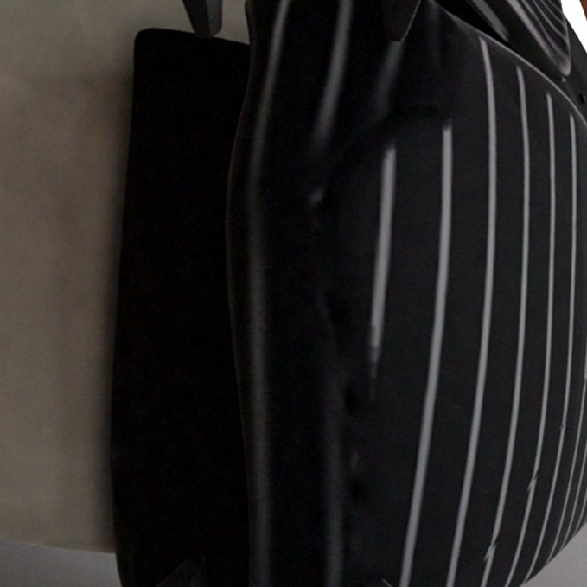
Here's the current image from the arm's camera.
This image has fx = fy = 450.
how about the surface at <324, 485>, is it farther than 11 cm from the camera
Nope.
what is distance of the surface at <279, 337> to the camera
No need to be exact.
The surface at <279, 337> lies at roughly 8 cm from the camera.
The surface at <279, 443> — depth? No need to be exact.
Looking through the camera, the surface at <279, 443> is about 8 cm away.
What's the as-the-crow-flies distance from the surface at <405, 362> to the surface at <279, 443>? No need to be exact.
The direct distance between the surface at <405, 362> and the surface at <279, 443> works out to 3 cm.
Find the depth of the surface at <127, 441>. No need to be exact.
The distance from the camera to the surface at <127, 441> comes out to 9 cm.
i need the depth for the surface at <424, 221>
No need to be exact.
In camera coordinates, the surface at <424, 221> has a depth of 8 cm.
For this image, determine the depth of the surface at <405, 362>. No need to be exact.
From the look of it, the surface at <405, 362> is 8 cm from the camera.
